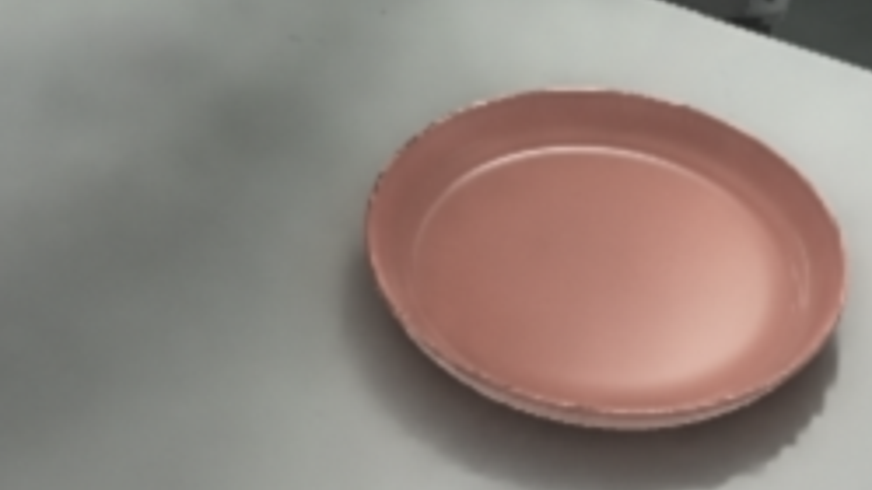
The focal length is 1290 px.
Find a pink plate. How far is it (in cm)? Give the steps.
Location: (656, 264)
Endpoints: (368, 257), (846, 257)
Apparent size = 846 - 368 = 478 px
True size ≈ 19.9 cm
Depth = focal length × true size / apparent size = 1290 × 19.9 / 478 = 53.7 cm
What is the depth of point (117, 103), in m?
0.634
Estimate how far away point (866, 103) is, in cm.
66.8
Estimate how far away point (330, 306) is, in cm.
52.7
